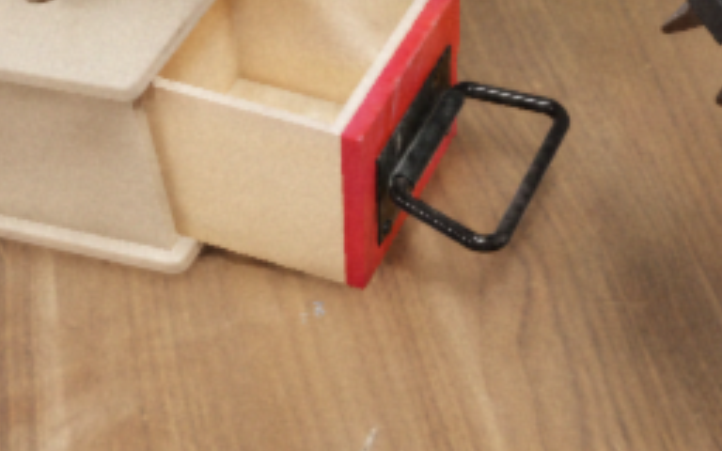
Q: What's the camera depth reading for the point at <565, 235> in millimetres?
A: 810
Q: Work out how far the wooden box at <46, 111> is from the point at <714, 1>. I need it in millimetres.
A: 332
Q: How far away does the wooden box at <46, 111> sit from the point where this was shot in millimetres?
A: 790
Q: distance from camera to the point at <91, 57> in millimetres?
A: 764
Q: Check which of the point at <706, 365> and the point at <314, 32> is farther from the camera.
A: point at <314, 32>
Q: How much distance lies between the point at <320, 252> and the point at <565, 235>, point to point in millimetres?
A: 111
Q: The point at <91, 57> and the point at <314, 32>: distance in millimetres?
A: 134
